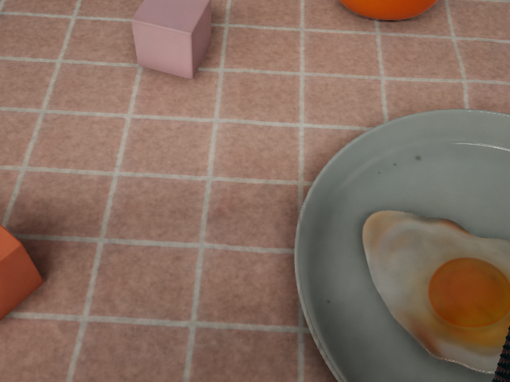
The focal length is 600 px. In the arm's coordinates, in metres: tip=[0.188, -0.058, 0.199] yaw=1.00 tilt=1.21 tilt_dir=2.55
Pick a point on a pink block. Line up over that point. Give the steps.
Pink block: at (178, 44)
Spot straight below the gripper: below the image
Gap right in the image ≈ -0.034 m
Gap up in the image ≈ 0.211 m
Image right, in the arm's axes = (cos(yaw), sin(yaw)) = (cos(1.00), sin(1.00)) = (0.540, 0.841)
Image up, in the arm's axes = (-sin(yaw), cos(yaw)) = (-0.841, 0.540)
Move = gap right * image right + gap up * image up = -0.034 * (0.540, 0.841) + 0.211 * (-0.841, 0.540) = (-0.196, 0.085) m
New position = tip + move = (0.188, -0.058) + (-0.196, 0.085) = (-0.008, 0.027) m
Distance to move = sqrt((-0.196)^2 + 0.085^2) = 0.214 m
Lined up before the move (within 0.02 m)? 0.214 >= 0.02, so no
